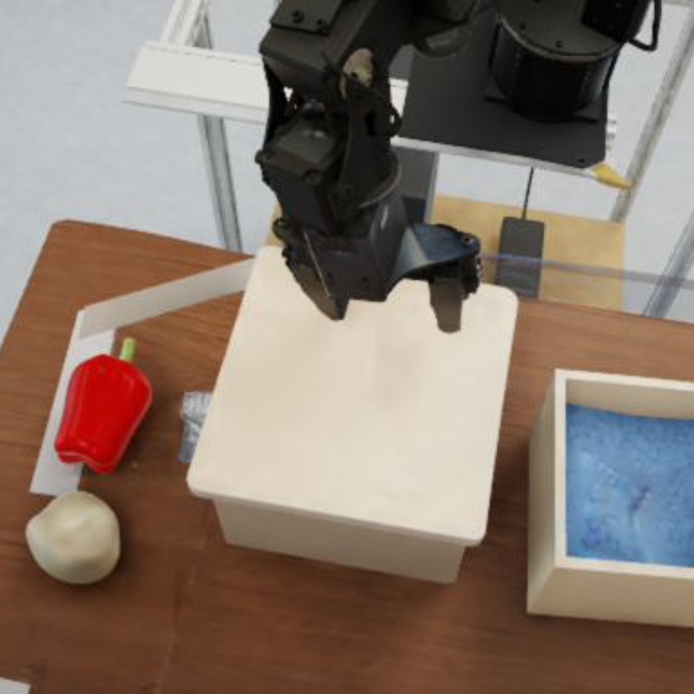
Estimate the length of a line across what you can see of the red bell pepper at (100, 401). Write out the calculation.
Physical size: about 4.8 cm
Endpoints: (67, 393), (146, 413)
Apparent size = sqrt((146 - 67)^2 + (413 - 393)^2) = 81 px
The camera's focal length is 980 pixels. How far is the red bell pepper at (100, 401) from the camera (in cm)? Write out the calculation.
Distance = focal length * physical size / apparent size = 980 * 4.8 / 81 = 58.1 cm
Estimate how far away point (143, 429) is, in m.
0.602
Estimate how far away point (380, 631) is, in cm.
55.3
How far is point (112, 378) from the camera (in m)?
0.569
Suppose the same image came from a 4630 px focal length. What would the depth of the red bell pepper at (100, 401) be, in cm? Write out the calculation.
Distance = focal length * physical size / apparent size = 4630 * 4.8 / 81 = 274.4 cm
